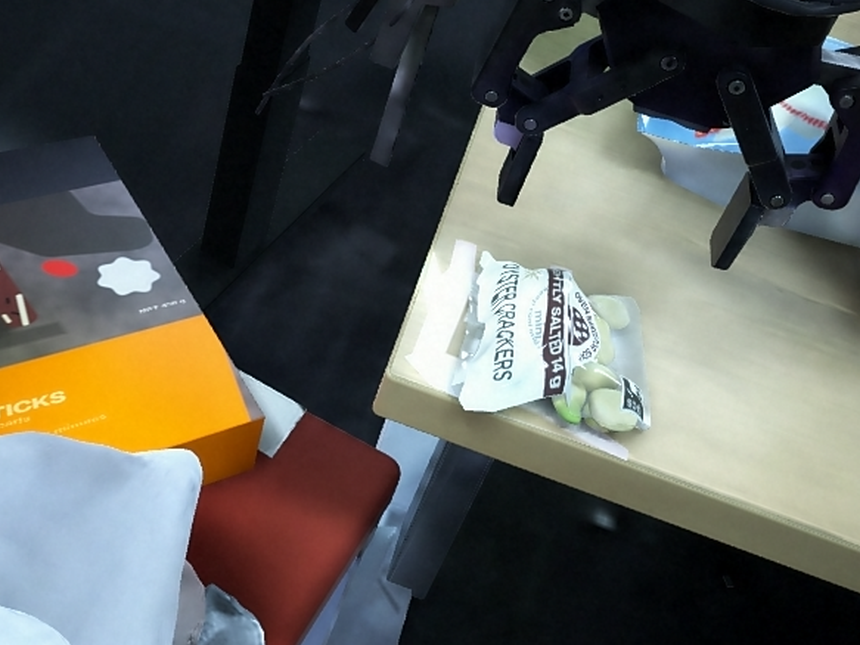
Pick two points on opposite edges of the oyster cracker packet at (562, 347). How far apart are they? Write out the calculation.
Real span: about 8.7 cm
Edge pixels: (466, 328), (646, 365)
Span in pixels = sqrt((646 - 466)^2 + (365 - 328)^2) = 184 px
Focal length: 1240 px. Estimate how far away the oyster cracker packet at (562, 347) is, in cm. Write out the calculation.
Depth = focal length * real span / span in pixels = 1240 * 8.7 / 184 = 58.6 cm
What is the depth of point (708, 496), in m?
0.532
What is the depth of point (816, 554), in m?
0.538
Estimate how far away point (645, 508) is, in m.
0.547
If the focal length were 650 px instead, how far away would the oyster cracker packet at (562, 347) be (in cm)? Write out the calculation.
Depth = focal length * real span / span in pixels = 650 * 8.7 / 184 = 30.7 cm
